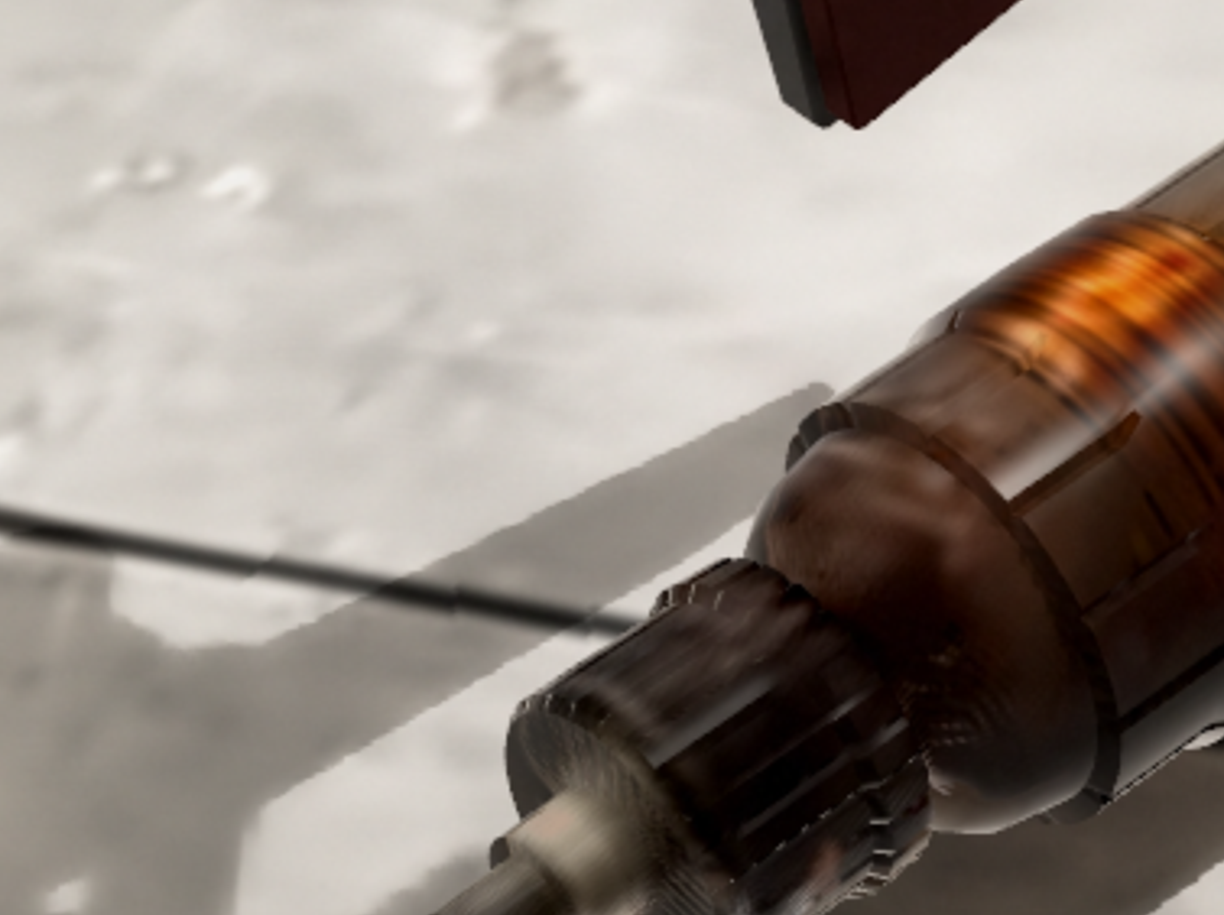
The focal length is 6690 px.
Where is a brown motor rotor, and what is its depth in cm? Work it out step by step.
Pixel: (1060, 475)
Opposite edges: (834, 398), (1106, 806)
Size in pixels = sqrt((1106 - 834)^2 + (806 - 398)^2) = 490 px
Physical size ≈ 3.4 cm
Distance from the camera = focal length * physical size / size in pixels = 6690 * 3.4 / 490 = 46.4 cm
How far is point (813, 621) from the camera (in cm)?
44.6
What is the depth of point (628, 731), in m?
0.44
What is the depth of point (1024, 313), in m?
0.46
